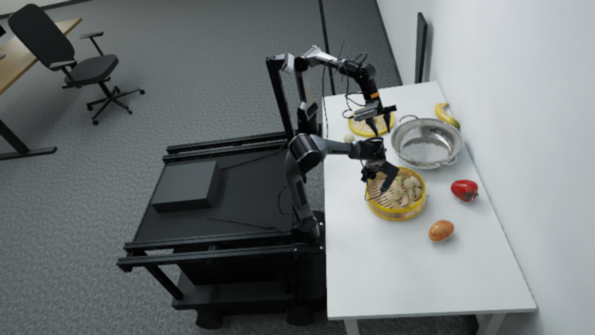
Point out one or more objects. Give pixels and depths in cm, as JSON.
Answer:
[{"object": "bamboo steamer", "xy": [390, 213], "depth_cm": 128.5}, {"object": "brown potato", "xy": [441, 233], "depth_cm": 118.3}, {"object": "red bell pepper", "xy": [463, 191], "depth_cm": 127.1}, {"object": "silver pot", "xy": [441, 142], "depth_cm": 154.2}]

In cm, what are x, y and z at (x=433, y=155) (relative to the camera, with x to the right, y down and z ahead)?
(57.0, -5.0, 149.8)

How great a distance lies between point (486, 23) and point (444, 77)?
22.70 inches

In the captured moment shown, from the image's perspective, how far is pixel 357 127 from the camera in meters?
1.687

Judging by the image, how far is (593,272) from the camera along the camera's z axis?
2.480ft

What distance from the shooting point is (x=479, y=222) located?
1239mm

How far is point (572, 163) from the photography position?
30.94 inches

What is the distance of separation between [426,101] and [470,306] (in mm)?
1027

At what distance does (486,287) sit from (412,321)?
791 mm

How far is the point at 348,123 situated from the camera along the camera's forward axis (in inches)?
68.04

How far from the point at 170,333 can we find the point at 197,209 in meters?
0.870

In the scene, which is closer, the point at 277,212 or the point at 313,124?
the point at 277,212

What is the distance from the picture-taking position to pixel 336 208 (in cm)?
140.1

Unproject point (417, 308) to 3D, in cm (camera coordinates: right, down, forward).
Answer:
(36.2, 42.5, 108.0)

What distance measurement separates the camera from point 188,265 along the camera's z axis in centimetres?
171.1

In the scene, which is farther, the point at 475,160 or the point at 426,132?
the point at 426,132

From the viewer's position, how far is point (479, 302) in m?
1.057

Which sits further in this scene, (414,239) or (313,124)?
(313,124)
